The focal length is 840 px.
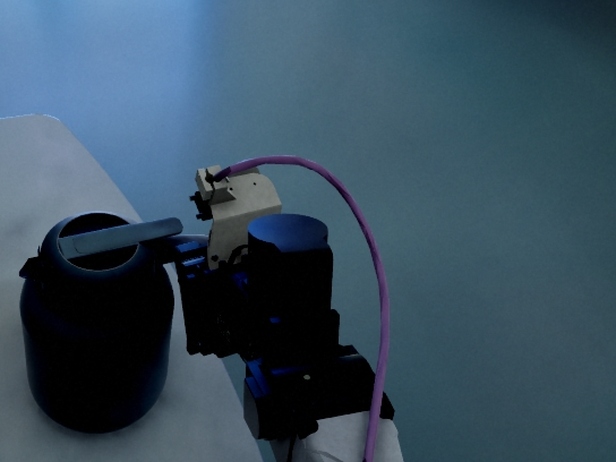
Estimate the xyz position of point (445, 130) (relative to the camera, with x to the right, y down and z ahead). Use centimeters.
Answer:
(41.6, -30.3, 254.4)

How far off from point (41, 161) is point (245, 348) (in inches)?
23.04

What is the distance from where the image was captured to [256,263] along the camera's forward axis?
58.5 cm

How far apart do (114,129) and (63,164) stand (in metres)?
1.20

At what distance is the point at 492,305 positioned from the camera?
208.7 centimetres

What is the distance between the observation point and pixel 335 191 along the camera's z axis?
226.6cm

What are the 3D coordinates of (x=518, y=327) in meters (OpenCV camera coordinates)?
(0.513, 0.237, 2.051)

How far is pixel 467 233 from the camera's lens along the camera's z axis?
2248mm

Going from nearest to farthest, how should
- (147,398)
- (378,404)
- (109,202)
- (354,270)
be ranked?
1. (378,404)
2. (147,398)
3. (109,202)
4. (354,270)

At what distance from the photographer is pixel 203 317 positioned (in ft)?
2.25

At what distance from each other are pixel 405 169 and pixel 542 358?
677 mm

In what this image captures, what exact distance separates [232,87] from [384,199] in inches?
23.06

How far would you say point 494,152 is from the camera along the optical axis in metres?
2.52

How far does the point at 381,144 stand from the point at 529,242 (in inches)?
20.06

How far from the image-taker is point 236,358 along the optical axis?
1.84 m

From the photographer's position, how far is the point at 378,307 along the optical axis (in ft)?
6.61

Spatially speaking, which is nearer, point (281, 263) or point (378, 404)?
point (378, 404)

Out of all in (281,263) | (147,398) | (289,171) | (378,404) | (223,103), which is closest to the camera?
(378,404)

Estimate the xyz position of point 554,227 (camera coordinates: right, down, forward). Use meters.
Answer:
(0.685, -0.011, 2.333)

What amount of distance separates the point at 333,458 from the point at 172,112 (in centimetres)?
196.2

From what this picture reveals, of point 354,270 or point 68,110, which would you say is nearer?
point 354,270

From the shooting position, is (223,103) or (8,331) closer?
(8,331)

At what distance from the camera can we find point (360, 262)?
210.5 cm
